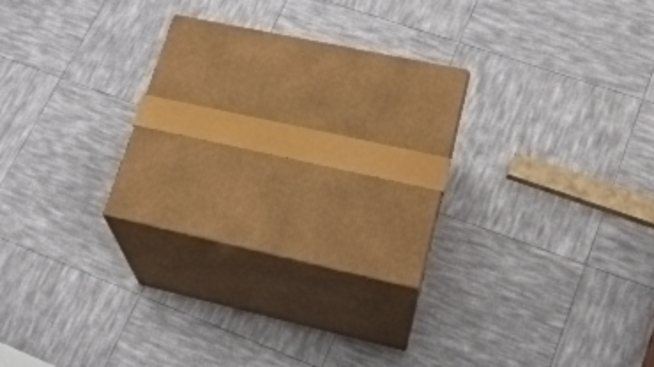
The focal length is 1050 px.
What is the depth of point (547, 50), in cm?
171.3
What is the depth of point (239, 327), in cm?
158.7
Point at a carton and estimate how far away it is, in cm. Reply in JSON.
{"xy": [269, 187], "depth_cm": 136.2}
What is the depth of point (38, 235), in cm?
168.6
